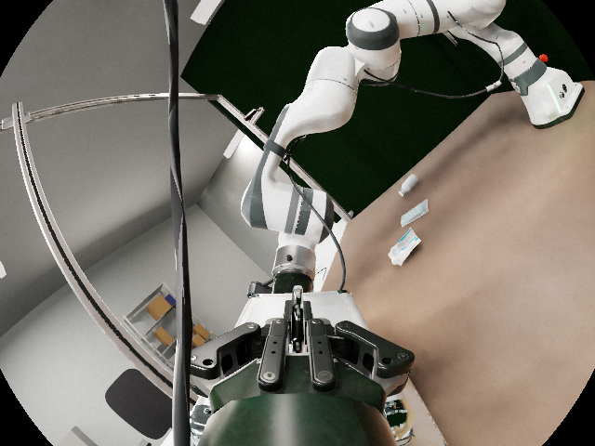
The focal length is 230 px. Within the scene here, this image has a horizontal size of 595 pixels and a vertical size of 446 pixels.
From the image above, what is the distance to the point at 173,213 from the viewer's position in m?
0.077

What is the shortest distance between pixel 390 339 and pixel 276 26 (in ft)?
5.909

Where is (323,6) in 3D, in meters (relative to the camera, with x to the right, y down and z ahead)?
(0.167, -1.418, 1.004)

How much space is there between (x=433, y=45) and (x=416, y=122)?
537 millimetres

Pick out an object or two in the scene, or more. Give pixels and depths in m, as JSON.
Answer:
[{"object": "gauze", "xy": [416, 214], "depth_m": 0.665}]

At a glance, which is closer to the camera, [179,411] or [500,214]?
[179,411]

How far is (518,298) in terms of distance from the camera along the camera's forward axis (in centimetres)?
19.5

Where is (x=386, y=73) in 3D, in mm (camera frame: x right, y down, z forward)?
(192, -323, 395)

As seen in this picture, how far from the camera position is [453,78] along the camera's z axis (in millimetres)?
951

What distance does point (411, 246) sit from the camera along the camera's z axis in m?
0.522

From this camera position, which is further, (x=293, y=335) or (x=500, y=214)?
(x=500, y=214)

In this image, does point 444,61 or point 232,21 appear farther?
point 232,21

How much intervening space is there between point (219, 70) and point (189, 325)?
6.370 feet

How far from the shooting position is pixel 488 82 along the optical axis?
2.277 ft

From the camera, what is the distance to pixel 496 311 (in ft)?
0.709

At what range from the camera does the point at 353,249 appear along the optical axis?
930 millimetres

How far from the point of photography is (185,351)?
57mm

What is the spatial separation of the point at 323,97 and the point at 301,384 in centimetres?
42.0
